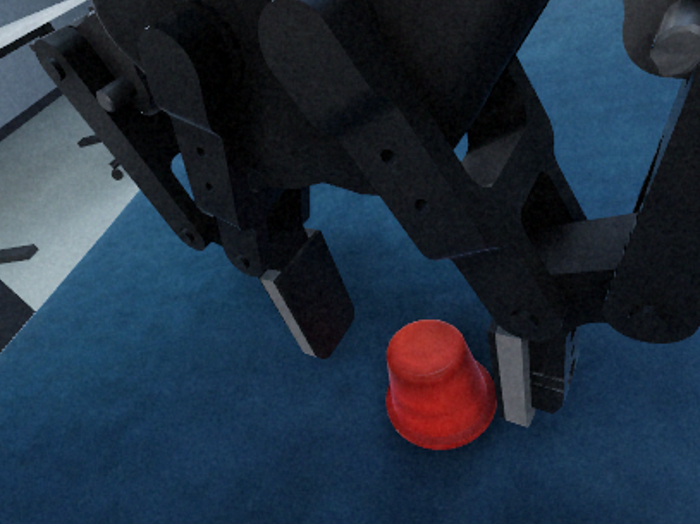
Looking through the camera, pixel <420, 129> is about 0.064m away.
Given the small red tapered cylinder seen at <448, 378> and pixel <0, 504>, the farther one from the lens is pixel <0, 504>.
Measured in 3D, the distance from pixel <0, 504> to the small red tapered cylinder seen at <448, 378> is 0.171m.
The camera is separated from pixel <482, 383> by 0.135m.
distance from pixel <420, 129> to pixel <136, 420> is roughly 0.165m
